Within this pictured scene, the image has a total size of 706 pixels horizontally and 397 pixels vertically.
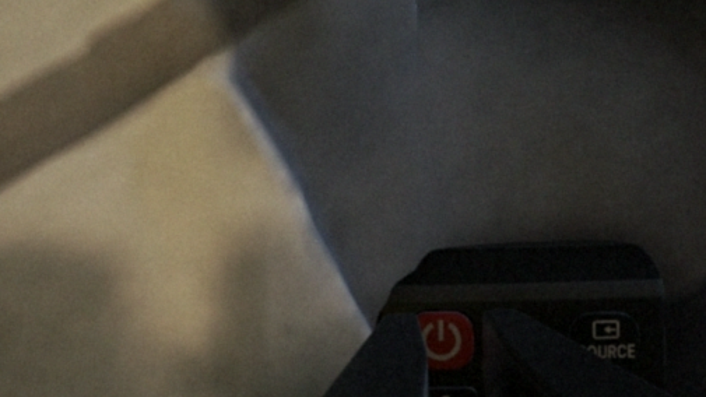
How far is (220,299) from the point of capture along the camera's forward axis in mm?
106

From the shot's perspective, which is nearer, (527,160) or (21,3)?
(21,3)

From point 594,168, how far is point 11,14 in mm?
88

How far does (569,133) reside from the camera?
5.14 inches

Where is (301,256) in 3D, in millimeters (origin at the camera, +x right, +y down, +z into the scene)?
(-7, 8, 107)

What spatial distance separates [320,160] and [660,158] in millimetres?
57

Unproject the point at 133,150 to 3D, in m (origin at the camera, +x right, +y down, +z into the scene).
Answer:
(-0.028, -0.006, 0.103)

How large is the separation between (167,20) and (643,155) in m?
0.076

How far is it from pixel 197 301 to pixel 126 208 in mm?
15

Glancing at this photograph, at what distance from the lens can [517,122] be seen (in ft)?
0.425

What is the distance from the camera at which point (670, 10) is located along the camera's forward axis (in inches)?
5.14

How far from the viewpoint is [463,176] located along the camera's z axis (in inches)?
5.04

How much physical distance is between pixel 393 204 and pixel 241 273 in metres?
0.027

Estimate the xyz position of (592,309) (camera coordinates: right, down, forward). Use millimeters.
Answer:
(35, 16, 121)

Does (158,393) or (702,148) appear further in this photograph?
(702,148)

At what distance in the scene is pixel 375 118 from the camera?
115 mm

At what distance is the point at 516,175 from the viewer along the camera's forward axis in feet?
0.429

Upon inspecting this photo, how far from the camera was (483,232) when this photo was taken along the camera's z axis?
13.1cm

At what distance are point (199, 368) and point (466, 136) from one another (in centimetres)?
5.3

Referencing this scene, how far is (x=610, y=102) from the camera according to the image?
0.429 feet

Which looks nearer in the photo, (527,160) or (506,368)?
(506,368)
